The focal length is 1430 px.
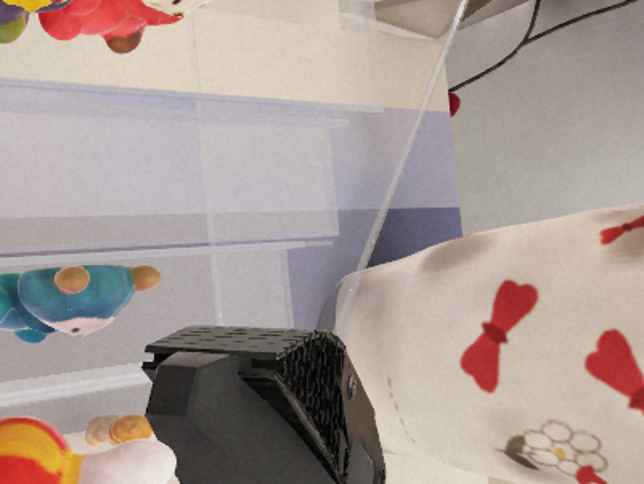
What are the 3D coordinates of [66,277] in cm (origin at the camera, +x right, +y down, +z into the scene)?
(-6.7, 0.9, 37.0)

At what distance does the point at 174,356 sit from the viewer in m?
0.247

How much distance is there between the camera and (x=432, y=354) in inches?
22.31

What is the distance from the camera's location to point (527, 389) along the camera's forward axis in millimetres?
540

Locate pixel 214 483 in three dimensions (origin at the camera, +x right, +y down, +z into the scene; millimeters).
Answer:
(-20, 44, 260)

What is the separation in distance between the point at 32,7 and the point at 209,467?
0.454 ft

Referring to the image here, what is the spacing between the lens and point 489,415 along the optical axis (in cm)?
55.5

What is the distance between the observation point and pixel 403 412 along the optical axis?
58.7 centimetres

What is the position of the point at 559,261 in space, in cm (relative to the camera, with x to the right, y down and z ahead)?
(8.8, 0.7, 53.7)

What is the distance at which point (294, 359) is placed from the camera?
0.853 ft

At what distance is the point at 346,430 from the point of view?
292 millimetres

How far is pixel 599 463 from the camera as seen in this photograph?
0.533 metres

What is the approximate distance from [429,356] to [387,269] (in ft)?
0.182

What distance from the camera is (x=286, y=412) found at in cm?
26.3

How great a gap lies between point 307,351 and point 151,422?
4.0cm
